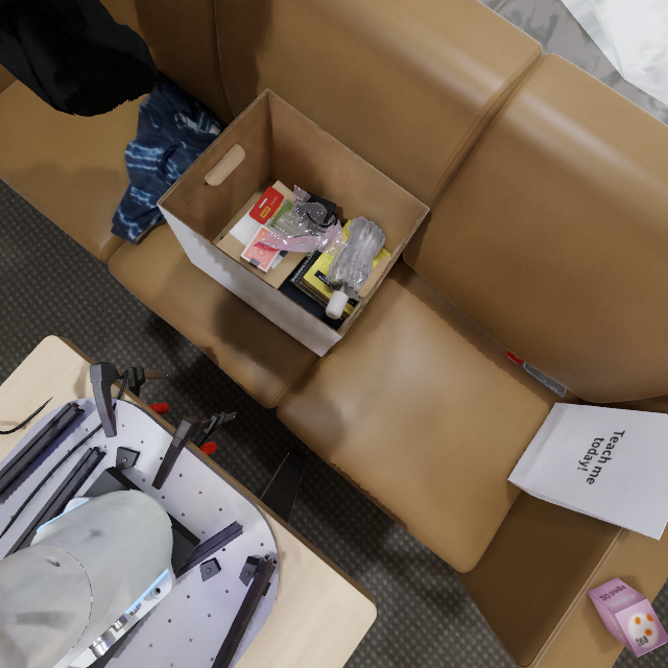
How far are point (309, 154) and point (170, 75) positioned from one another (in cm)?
51.2

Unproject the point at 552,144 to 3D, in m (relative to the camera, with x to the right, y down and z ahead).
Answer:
(0.326, -0.283, 0.516)

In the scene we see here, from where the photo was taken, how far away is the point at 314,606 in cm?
51.3

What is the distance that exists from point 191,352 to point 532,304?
44.07 inches

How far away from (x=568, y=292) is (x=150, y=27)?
3.559 ft

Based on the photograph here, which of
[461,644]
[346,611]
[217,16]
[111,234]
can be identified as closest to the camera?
[346,611]

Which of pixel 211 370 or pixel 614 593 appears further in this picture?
pixel 211 370

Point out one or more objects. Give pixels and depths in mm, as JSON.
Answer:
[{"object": "white wedge", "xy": [582, 444], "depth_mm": 720}, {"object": "cardboard box", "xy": [259, 148], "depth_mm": 765}, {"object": "clear plastic bag", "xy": [317, 215], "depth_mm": 768}]

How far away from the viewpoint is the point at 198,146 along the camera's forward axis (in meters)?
0.925

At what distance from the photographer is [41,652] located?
281 mm

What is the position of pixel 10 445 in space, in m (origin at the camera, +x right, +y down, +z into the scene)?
(-0.511, 0.176, 0.547)

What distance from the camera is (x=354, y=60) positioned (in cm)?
58.5

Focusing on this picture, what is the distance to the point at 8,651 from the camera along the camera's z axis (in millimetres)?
249

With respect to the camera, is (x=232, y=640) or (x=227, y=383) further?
(x=227, y=383)

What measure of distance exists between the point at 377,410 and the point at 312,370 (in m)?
0.188

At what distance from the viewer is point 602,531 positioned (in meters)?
0.597

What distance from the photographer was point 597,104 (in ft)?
1.668

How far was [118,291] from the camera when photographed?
4.355ft
